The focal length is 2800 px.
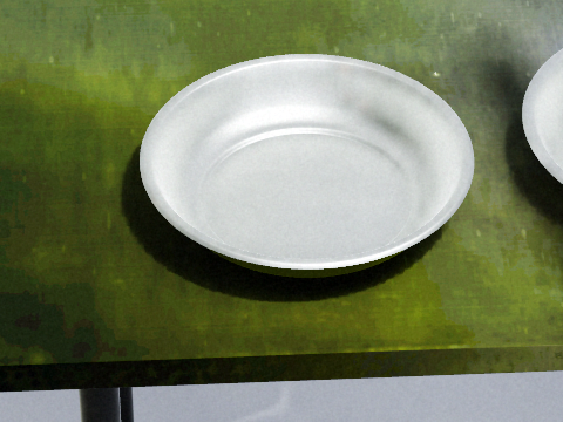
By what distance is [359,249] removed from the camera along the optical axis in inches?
54.49

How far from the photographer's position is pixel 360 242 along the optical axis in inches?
54.64

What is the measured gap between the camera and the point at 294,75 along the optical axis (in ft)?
4.770

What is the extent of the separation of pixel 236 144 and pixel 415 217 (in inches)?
4.23

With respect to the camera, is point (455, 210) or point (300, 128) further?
point (300, 128)

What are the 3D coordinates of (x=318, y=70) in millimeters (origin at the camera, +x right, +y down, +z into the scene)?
(19, -73, 1453)

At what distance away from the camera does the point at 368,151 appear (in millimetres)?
1441

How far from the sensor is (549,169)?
1386 mm

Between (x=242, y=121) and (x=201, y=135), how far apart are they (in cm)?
2.6

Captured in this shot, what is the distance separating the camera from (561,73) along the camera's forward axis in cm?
145.2

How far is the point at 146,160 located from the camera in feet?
4.560

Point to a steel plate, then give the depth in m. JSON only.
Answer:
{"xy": [251, 135], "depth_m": 1.447}

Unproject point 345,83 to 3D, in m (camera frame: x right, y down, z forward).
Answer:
(0.033, -0.066, 1.453)

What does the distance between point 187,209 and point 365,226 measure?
9.0cm

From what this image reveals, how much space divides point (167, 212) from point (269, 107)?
12.1 cm

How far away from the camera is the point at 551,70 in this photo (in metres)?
1.446
